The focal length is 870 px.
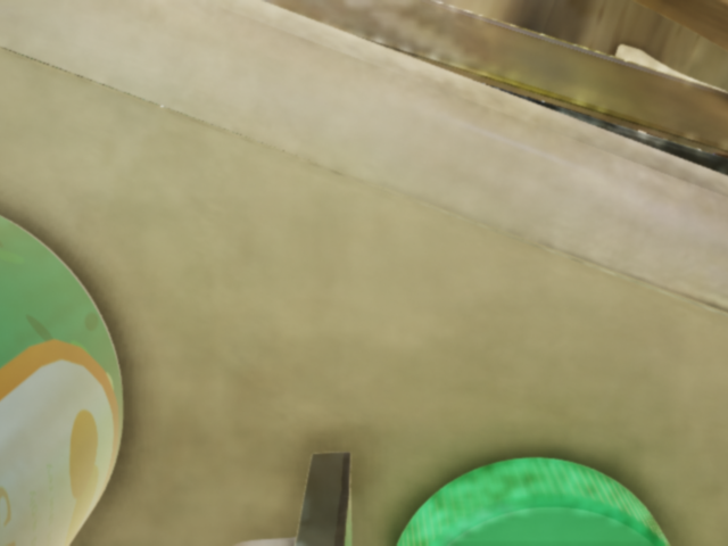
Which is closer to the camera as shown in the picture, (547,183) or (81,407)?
(81,407)

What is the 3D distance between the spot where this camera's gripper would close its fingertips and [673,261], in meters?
0.049

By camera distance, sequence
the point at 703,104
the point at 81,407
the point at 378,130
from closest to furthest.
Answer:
the point at 81,407 → the point at 378,130 → the point at 703,104

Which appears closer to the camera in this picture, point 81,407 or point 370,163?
point 81,407

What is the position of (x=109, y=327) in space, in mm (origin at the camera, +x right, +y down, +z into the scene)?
(-50, 11, 171)

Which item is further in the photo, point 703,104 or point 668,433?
point 703,104

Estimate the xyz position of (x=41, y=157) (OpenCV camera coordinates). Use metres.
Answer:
(-0.061, -0.022, 0.164)

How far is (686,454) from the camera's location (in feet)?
0.575

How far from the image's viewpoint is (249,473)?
6.96 inches

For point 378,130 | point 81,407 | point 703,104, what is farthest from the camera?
point 703,104

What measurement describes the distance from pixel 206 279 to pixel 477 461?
0.065 metres

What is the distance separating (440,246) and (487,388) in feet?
0.099

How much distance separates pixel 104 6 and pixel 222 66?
24 mm

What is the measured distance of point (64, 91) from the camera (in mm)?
162

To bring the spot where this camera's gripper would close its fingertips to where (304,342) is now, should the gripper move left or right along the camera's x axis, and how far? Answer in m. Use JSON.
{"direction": "left", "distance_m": 0.046}

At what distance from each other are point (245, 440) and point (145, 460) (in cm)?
2.1

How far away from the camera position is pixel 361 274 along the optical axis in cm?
16.8

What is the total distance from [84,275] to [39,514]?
0.190 ft

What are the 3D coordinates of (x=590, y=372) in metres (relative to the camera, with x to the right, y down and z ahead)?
(0.045, 0.020, 0.172)

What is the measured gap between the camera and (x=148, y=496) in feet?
0.584

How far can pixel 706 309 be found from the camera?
169 millimetres

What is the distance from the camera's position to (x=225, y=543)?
180 mm

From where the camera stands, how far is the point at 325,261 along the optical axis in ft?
0.550

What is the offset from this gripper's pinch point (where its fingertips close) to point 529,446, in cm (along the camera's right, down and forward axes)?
(-0.1, -0.5, 1.0)

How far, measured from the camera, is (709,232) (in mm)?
167

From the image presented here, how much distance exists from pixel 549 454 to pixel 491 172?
0.058 meters

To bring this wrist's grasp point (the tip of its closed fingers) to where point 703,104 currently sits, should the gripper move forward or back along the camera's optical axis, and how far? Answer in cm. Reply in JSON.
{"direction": "forward", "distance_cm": 31.5}
